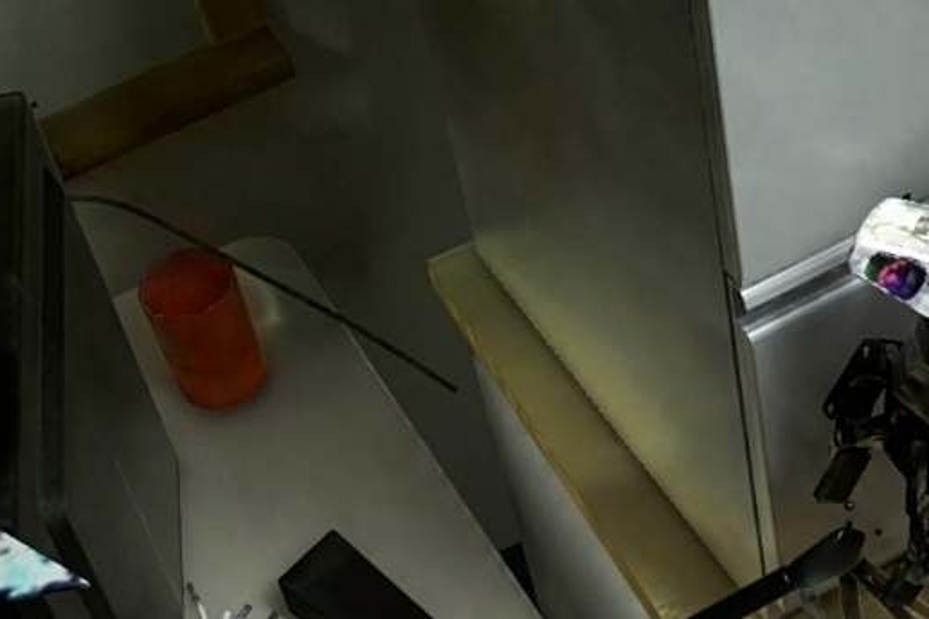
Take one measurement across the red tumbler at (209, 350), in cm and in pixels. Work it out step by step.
Physical size ≈ 14.2 cm
Endpoints: (175, 252), (229, 406)
Size in the image = sqrt((229 - 175)^2 + (406 - 252)^2) = 163 px
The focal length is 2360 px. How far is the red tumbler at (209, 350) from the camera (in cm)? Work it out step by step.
Depth = focal length * physical size / size in the image = 2360 * 14.2 / 163 = 205.6 cm
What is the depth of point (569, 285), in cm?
169.1
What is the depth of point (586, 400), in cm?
179.2
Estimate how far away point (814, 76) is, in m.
1.261
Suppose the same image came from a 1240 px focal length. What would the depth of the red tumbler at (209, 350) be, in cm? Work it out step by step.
Depth = focal length * physical size / size in the image = 1240 * 14.2 / 163 = 108.0 cm
